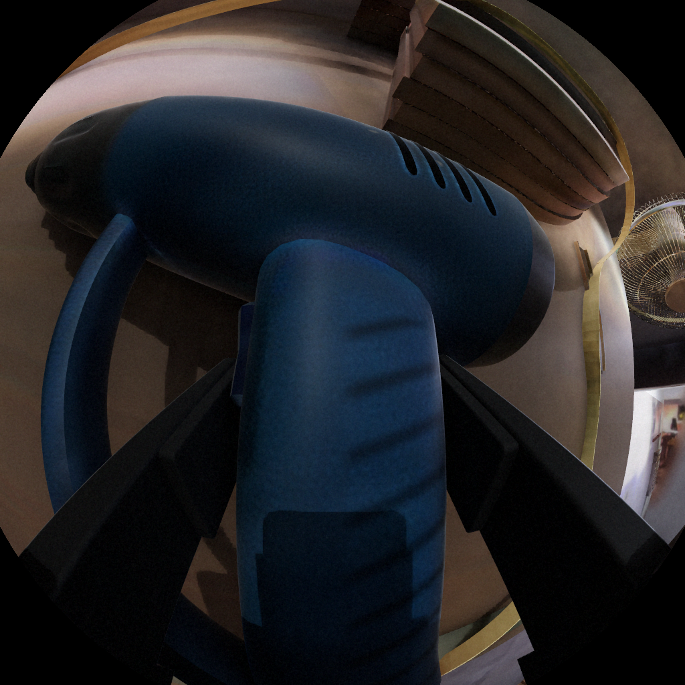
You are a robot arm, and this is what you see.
- please estimate depth for the rounded shelf board at (468, 148)
[mm]
- 147 millimeters.
- Checking: how far is the surface at (471, 112) from my camera right now? [mm]
- 115 millimeters.
- What's the z-distance of the electric fan at (634, 266) from the camera? [mm]
- 334 millimeters.
